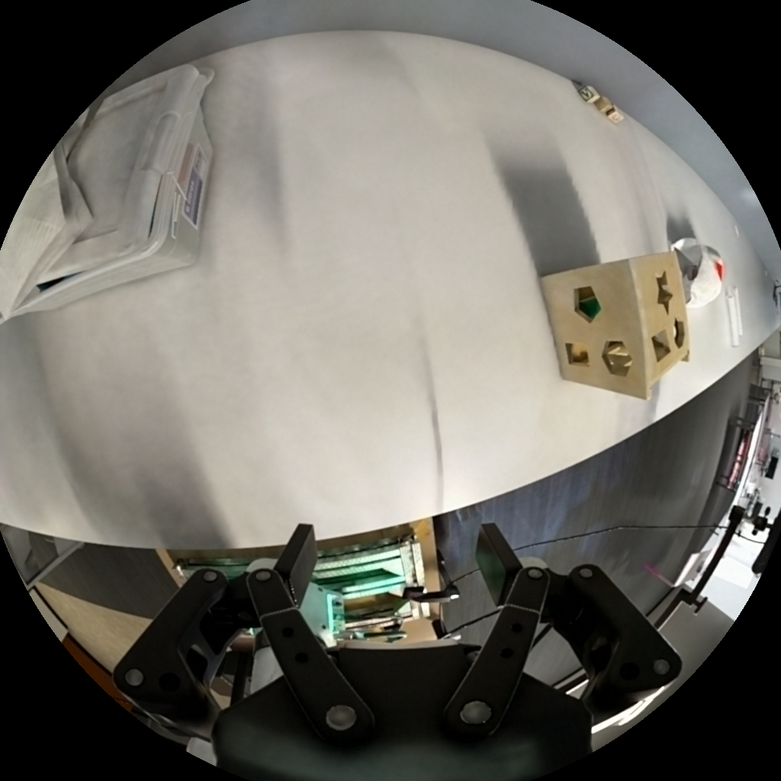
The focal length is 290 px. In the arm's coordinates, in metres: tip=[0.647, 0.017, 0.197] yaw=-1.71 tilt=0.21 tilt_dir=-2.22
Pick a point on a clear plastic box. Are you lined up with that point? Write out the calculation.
Clear plastic box: at (194, 141)
Going straight down, the gripper lands at: (362, 427)
Offset right in the picture ≈ -0.172 m
Offset up in the picture ≈ 0.301 m
Picture right, in the arm's axes = (cos(yaw), sin(yaw)) = (cos(-1.71), sin(-1.71)) = (-0.139, -0.990)
Picture up, in the arm's axes = (-sin(yaw), cos(yaw)) = (0.990, -0.139)
Move = offset right × picture right + offset up × picture up = -0.172 × (-0.139, -0.990) + 0.301 × (0.990, -0.139) = (0.322, 0.128) m
Goal = tip + move = (0.647, 0.017) + (0.322, 0.128) = (0.969, 0.145) m
Distance to move = √(0.322² + 0.128²) = 0.347 m
Lined up (within 0.02 m)? 0.347 ≥ 0.02, so no
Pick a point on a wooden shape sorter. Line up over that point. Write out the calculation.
Wooden shape sorter: at (654, 301)
Going straight down, the gripper lands at: (362, 427)
Offset right in the picture ≈ 0.273 m
Offset up in the picture ≈ 0.145 m
Picture right, in the arm's axes = (cos(yaw), sin(yaw)) = (cos(-1.71), sin(-1.71)) = (-0.139, -0.990)
Picture up, in the arm's axes = (-sin(yaw), cos(yaw)) = (0.990, -0.139)
Move = offset right × picture right + offset up × picture up = 0.273 × (-0.139, -0.990) + 0.145 × (0.990, -0.139) = (0.106, -0.290) m
Goal = tip + move = (0.647, 0.017) + (0.106, -0.290) = (0.753, -0.273) m
Distance to move = √(0.106² + (-0.290)²) = 0.309 m
Lined up before moving (within 0.02 m)? 0.309 ≥ 0.02, so no
